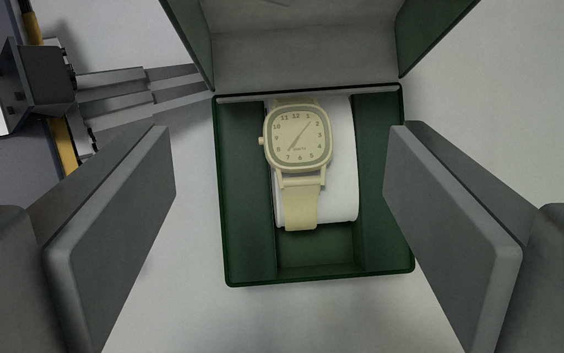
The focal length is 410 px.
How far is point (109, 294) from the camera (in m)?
0.057
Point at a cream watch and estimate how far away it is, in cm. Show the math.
Pixel: (298, 124)
Endpoints: (292, 97), (302, 229)
Span in pixels = sqrt((302 - 292)^2 + (229 - 97)^2) = 132 px
True span ≈ 6.9 cm
Depth = focal length * true span / span in pixels = 410 * 6.9 / 132 = 21.4 cm
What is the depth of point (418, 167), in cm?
7.2
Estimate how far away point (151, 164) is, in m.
0.077
